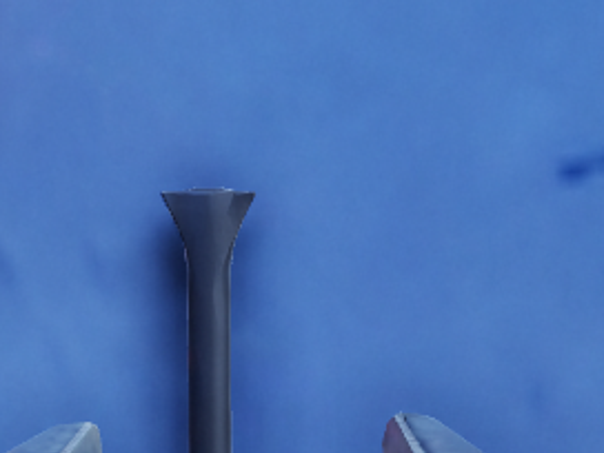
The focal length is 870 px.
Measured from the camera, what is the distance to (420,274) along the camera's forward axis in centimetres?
11.3

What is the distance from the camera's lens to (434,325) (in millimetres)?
113

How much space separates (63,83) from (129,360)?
1.41 inches

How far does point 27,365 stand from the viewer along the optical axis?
0.358 feet

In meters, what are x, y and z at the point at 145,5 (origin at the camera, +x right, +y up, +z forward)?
(-0.020, 0.027, 0.110)

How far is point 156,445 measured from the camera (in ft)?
0.361

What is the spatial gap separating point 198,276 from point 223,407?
16 millimetres

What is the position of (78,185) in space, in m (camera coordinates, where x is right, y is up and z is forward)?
(-0.028, 0.005, 0.110)

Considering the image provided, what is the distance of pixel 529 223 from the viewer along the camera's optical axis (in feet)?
0.372

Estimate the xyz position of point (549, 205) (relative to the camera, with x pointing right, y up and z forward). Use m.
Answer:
(0.031, 0.003, 0.114)

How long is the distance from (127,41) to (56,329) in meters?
0.037

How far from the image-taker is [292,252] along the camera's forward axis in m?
0.111

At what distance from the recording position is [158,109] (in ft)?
0.362

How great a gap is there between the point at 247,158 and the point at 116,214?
0.059 ft

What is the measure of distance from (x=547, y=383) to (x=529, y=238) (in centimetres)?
1.9

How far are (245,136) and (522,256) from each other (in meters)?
0.039

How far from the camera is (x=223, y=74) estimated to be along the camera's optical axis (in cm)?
11.1

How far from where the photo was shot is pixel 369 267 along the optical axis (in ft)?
0.368
